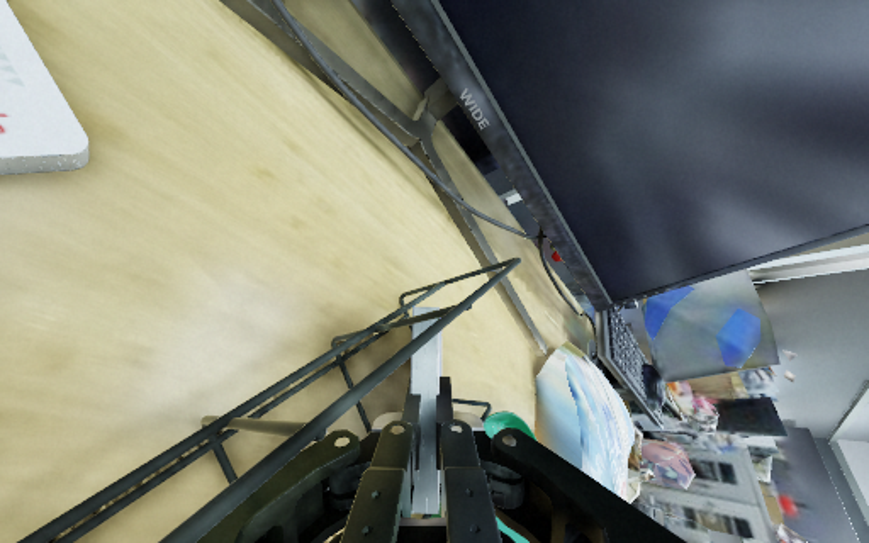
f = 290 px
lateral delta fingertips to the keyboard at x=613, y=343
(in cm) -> right: 29.7 cm
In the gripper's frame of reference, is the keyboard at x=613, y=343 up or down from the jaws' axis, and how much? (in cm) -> down: 9.3 cm
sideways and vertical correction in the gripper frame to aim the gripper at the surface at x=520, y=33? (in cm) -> right: 6.2 cm, then up: 22.4 cm
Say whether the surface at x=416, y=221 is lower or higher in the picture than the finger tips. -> higher
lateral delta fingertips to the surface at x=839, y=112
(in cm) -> right: 32.1 cm
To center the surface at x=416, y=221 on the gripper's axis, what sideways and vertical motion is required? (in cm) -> left: 1.4 cm, then up: 9.7 cm
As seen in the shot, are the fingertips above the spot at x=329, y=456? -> yes
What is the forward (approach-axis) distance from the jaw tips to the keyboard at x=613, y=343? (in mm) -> approx. 311 mm
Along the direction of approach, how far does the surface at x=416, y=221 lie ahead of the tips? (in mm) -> approx. 132 mm
